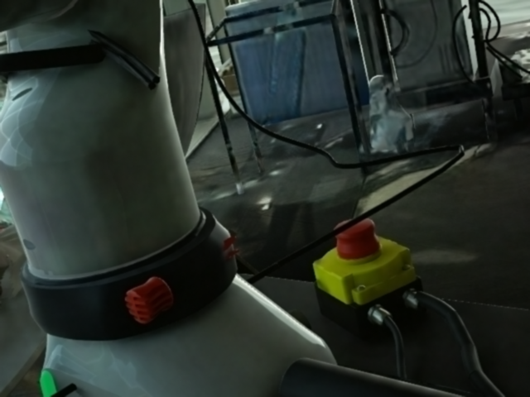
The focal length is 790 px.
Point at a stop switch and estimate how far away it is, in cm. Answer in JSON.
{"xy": [375, 281], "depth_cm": 67.0}
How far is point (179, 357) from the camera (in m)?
0.434
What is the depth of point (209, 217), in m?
0.496
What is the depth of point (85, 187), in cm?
42.8
